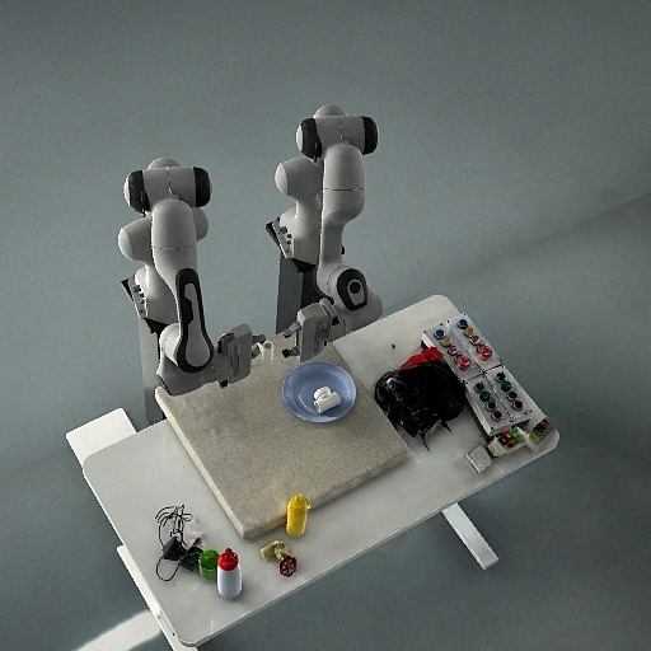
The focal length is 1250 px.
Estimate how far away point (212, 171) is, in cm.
499.3
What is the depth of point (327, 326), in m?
3.29
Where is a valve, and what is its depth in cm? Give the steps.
Location: (281, 556)
Edge pixels: (268, 545), (294, 571)
Apparent size = sqrt((294 - 268)**2 + (571 - 545)**2) = 37 px
Physical size ~ 9.6 cm
Distance = focal length * physical size / apparent size = 1250 * 9.6 / 37 = 324.3 cm
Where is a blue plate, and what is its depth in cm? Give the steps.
Location: (303, 396)
Edge pixels: (283, 391), (355, 391)
Apparent size = 355 - 283 = 72 px
Physical size ~ 19.8 cm
Distance = focal length * physical size / apparent size = 1250 * 19.8 / 72 = 343.8 cm
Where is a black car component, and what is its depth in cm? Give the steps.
Location: (412, 408)
Edge pixels: (395, 421), (421, 399)
Apparent size = sqrt((421 - 395)**2 + (421 - 399)**2) = 34 px
Physical size ~ 9.7 cm
Distance = focal length * physical size / apparent size = 1250 * 9.7 / 34 = 356.6 cm
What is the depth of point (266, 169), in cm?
501.7
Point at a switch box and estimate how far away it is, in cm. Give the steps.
Location: (505, 389)
Edge pixels: (495, 367), (525, 425)
Apparent size = sqrt((525 - 495)**2 + (425 - 367)**2) = 65 px
Physical size ~ 18.4 cm
Distance = focal length * physical size / apparent size = 1250 * 18.4 / 65 = 353.8 cm
